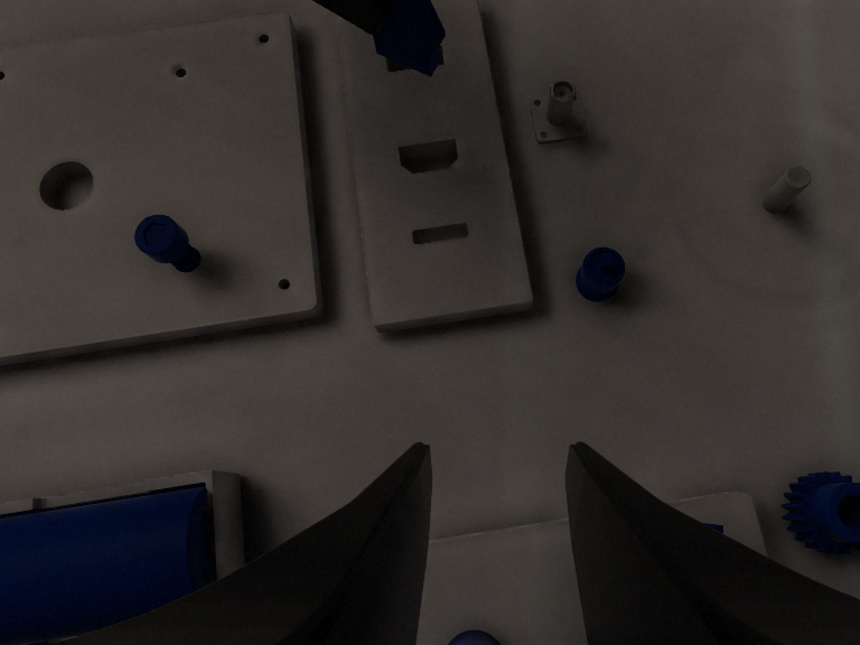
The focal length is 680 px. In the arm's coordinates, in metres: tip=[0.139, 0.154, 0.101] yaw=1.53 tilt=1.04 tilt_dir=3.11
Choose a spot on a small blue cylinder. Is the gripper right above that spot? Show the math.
Small blue cylinder: at (168, 241)
Where the gripper would land: (496, 477)
Error right in the picture ≈ -0.093 m
Error up in the picture ≈ 0.064 m
Picture right, in the arm's axes = (cos(yaw), sin(yaw)) = (cos(1.53), sin(1.53)) = (0.041, 0.999)
Picture up, in the arm's axes = (-sin(yaw), cos(yaw)) = (-0.999, 0.041)
Move = error right * picture right + error up * picture up = -0.093 * (0.041, 0.999) + 0.064 * (-0.999, 0.041) = (-0.068, -0.090) m
Target = tip + move = (0.139, 0.154) + (-0.068, -0.090) = (0.071, 0.064) m
Length of the move = sqrt((-0.068)^2 + (-0.090)^2) = 0.113 m
Lined up (within 0.02 m)? 0.113 >= 0.02, so no
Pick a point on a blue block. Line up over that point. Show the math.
Blue block: at (403, 37)
Where the gripper would land: (496, 477)
Error right in the picture ≈ -0.026 m
Error up in the picture ≈ 0.116 m
Picture right, in the arm's axes = (cos(yaw), sin(yaw)) = (cos(1.53), sin(1.53)) = (0.041, 0.999)
Picture up, in the arm's axes = (-sin(yaw), cos(yaw)) = (-0.999, 0.041)
Move = error right * picture right + error up * picture up = -0.026 * (0.041, 0.999) + 0.116 * (-0.999, 0.041) = (-0.117, -0.021) m
Target = tip + move = (0.139, 0.154) + (-0.117, -0.021) = (0.022, 0.133) m
Length of the move = sqrt((-0.117)^2 + (-0.021)^2) = 0.119 m
Already lined up (within 0.02 m)? 0.119 >= 0.02, so no
